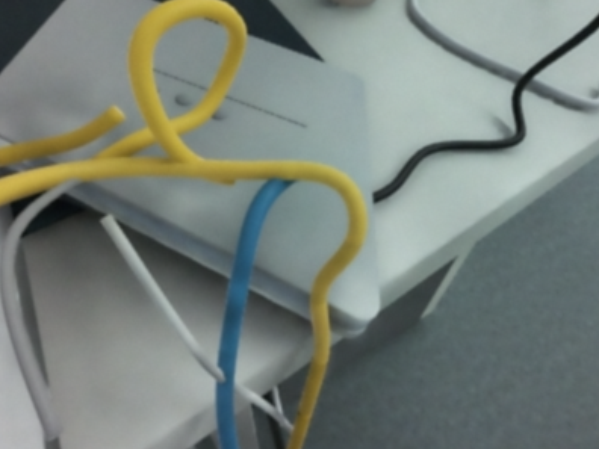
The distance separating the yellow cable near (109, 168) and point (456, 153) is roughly two hundred ten millimetres.
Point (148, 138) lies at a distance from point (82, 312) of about ninety-four millimetres.
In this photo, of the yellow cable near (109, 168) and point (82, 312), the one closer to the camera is the yellow cable near (109, 168).
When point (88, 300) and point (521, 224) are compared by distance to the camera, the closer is point (88, 300).
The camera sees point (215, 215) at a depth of two hundred two millimetres.
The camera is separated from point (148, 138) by one hundred sixty-five millimetres.
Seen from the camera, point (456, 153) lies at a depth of two hundred seventy-seven millimetres.
